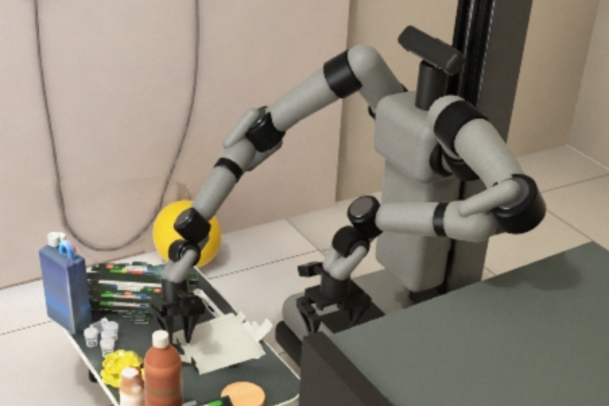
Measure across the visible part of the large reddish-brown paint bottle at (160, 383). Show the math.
Physical span ≈ 7.5 cm
Opposite edges: (144, 384), (182, 382)
Span in pixels = √((182 - 144)² + (384 - 382)²) = 38 px
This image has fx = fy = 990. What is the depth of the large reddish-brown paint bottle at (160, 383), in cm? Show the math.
Depth = focal length · physical span / span in pixels = 990 · 7.5 / 38 = 195.4 cm
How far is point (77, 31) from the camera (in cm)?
250.6
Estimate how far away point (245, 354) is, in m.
2.164
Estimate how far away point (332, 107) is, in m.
2.998
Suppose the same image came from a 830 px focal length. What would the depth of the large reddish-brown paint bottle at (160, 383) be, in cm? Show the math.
Depth = focal length · physical span / span in pixels = 830 · 7.5 / 38 = 163.8 cm
